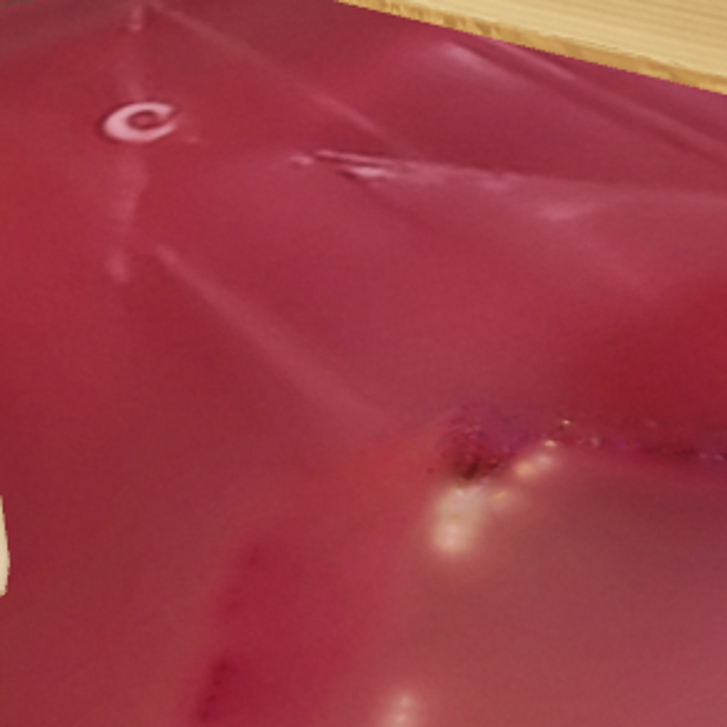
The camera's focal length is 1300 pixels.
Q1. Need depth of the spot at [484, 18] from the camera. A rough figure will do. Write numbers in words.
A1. Fifteen centimetres

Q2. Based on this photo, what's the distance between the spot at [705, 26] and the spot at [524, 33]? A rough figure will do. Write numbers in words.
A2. Two centimetres

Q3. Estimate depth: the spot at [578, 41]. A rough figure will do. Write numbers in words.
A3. Fourteen centimetres

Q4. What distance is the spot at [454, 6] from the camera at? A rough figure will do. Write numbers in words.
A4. Fifteen centimetres

